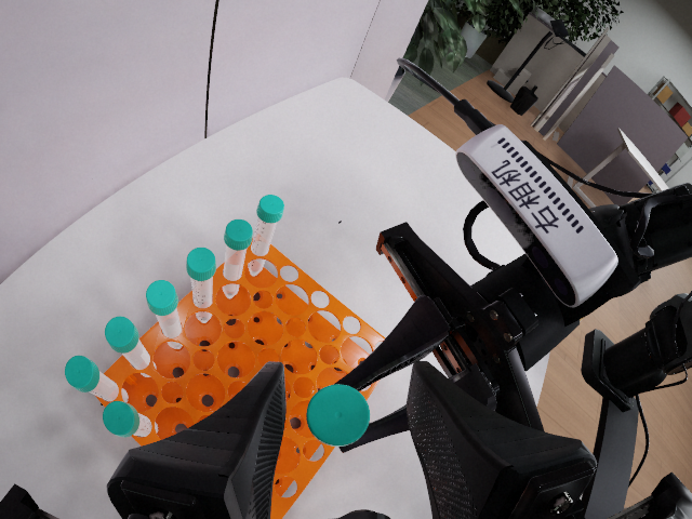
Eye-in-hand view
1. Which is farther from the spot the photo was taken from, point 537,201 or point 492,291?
Point 492,291, by depth.
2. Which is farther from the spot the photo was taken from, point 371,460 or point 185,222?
Point 185,222, by depth.
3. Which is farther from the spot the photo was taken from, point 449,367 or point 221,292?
Point 221,292, by depth.
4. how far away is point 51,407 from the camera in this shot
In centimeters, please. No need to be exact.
That's 20 centimetres.
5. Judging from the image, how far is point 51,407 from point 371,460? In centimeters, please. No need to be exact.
It's about 31 centimetres.
